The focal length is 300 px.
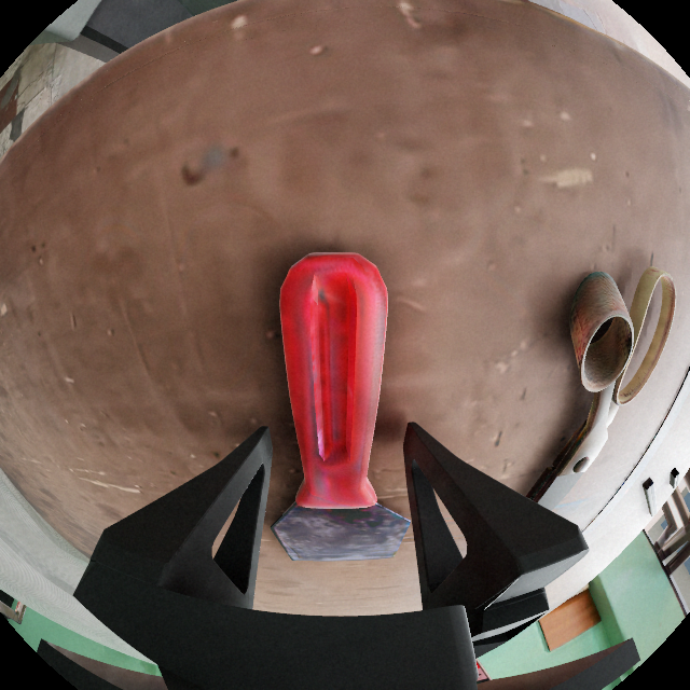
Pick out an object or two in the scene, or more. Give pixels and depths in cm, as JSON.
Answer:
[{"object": "red handled scraper", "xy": [340, 336], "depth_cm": 8.2}, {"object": "reddish-brown board", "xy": [561, 608], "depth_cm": 52.6}, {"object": "scissors", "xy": [605, 377], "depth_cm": 8.9}]

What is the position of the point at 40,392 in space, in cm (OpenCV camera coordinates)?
(-17.6, 2.8, 10.8)

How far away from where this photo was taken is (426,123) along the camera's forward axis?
0.222 ft

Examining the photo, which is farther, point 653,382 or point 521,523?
point 653,382

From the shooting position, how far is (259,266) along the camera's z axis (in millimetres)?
86

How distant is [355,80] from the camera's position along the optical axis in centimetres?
6.2

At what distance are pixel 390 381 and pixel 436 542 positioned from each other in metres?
0.06

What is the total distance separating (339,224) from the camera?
3.21 inches

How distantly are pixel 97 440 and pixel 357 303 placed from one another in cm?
16.2

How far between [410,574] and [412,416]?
18.0cm

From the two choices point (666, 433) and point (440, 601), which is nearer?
point (440, 601)

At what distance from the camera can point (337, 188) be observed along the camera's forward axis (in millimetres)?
77

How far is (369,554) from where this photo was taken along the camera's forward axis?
16.3 centimetres

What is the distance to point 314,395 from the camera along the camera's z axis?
0.09 metres

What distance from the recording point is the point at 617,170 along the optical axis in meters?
0.07

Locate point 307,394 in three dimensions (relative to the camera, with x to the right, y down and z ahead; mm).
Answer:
(-11, 14, 86)

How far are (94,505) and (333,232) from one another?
0.27 m

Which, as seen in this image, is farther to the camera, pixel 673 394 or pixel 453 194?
pixel 673 394
